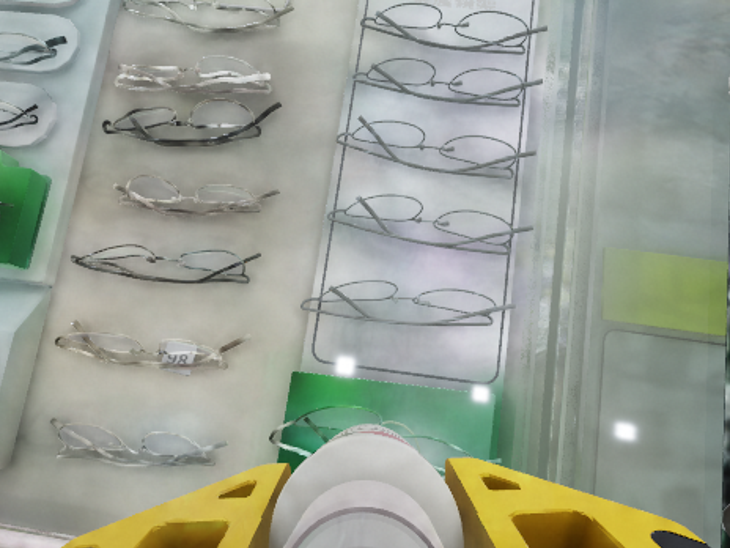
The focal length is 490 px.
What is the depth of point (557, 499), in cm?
7.2
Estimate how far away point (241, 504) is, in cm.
7.5
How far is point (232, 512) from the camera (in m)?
0.072
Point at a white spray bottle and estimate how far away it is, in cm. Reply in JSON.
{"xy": [340, 468], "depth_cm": 6.8}
